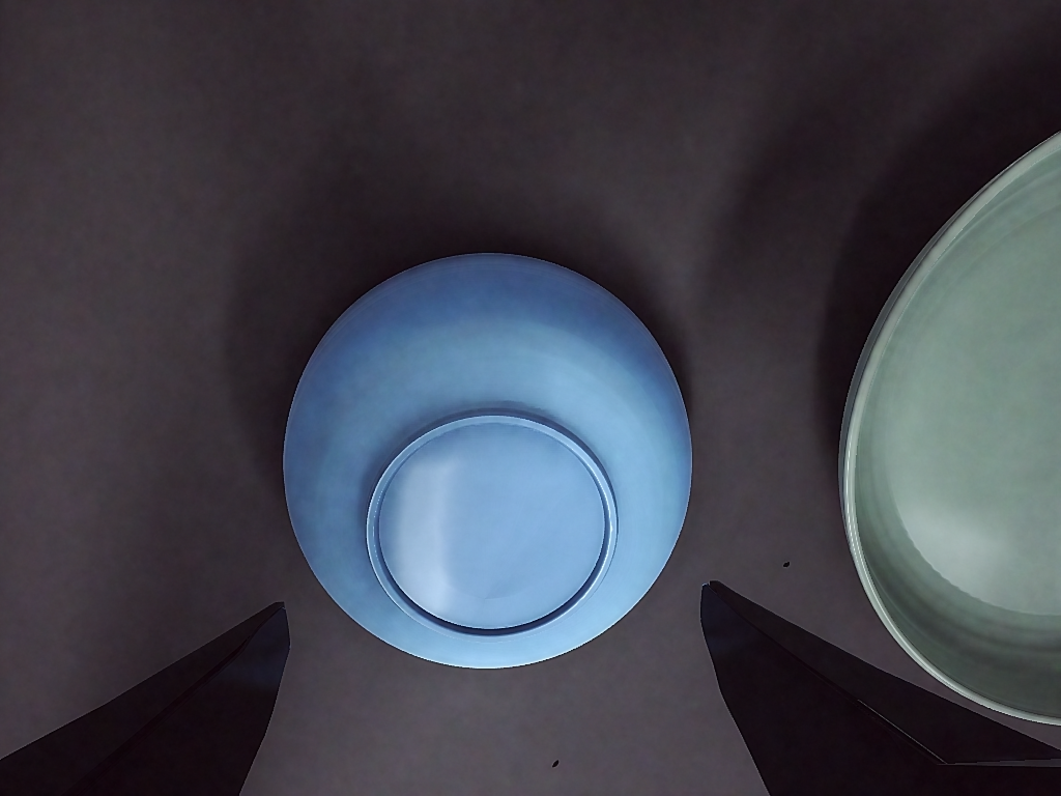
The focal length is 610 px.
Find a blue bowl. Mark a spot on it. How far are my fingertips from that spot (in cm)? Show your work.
Where the fingertips would meet: pixel (499, 613), depth ≈ 12.3 cm
Blue bowl: pixel (508, 448), depth ≈ 15.0 cm
Forward = object depth − fingertip depth = 15.0 − 12.3 = 2.7 cm
Right of the fingertips ≈ 0.1 cm
Down from the fingertips ≈ -3.1 cm
Distance = √(forward² + right² + down²) = √(2.7² + 0.1² + (-3.1)²) = 4.1 cm
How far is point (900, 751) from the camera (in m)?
0.072
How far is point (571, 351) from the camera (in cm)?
15.6
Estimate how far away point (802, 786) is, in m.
0.090
